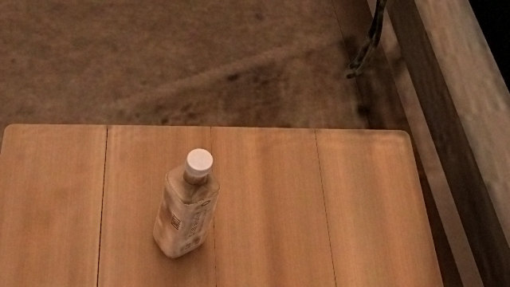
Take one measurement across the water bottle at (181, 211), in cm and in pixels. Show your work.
True span ~ 6.8 cm
Edges: (160, 206), (211, 219)
Apparent span = sqrt((211 - 160)**2 + (219 - 206)**2) = 53 px
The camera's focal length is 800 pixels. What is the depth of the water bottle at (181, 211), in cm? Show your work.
Distance = focal length * true span / apparent span = 800 * 6.8 / 53 = 102.6 cm
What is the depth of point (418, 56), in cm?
146.8
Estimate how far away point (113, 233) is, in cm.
108.0
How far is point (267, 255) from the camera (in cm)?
108.4
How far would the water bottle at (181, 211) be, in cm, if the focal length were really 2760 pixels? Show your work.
Distance = focal length * true span / apparent span = 2760 * 6.8 / 53 = 354.1 cm
